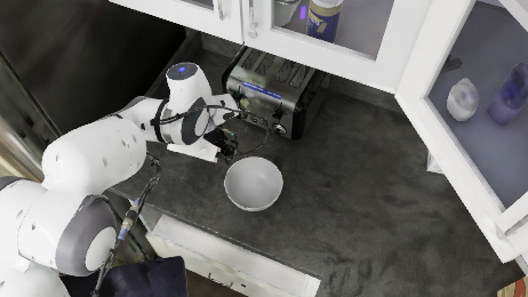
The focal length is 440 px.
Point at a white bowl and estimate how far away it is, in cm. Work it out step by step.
Location: (262, 182)
Endpoints: (234, 203), (274, 163)
Size in the image = √((274 − 234)² + (203 − 163)²) = 57 px
True size ≈ 16.7 cm
Depth = focal length × true size / size in the image = 440 × 16.7 / 57 = 128.9 cm
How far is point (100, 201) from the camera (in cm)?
66.0
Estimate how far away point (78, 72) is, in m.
1.115
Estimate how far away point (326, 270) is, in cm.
122.6
